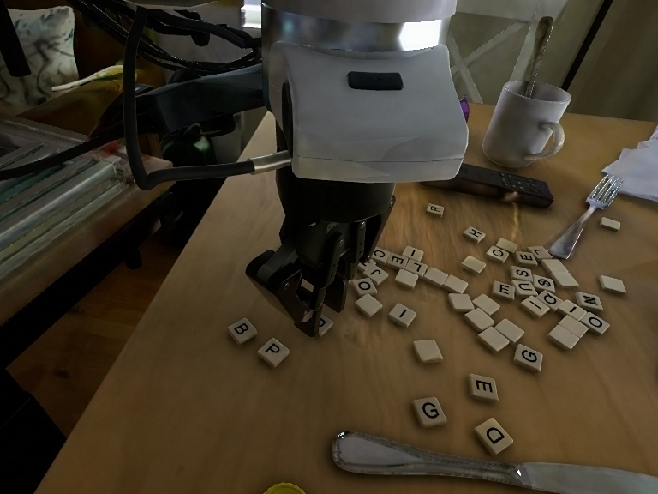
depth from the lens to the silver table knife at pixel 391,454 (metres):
0.26
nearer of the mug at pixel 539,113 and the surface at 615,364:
surface at 615,364
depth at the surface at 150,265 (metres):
1.42
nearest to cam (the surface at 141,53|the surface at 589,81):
surface at 141,53
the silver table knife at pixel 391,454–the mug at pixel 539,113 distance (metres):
0.47
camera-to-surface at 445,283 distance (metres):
0.39
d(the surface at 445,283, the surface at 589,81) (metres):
1.50
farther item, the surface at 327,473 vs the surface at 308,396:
surface at 308,396
